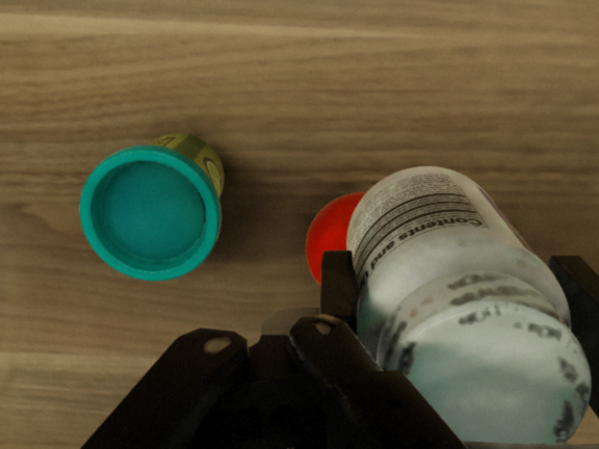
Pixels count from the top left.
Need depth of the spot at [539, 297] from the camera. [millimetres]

128

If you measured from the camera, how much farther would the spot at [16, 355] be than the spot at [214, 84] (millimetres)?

51

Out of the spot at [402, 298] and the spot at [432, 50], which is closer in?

spot at [402, 298]

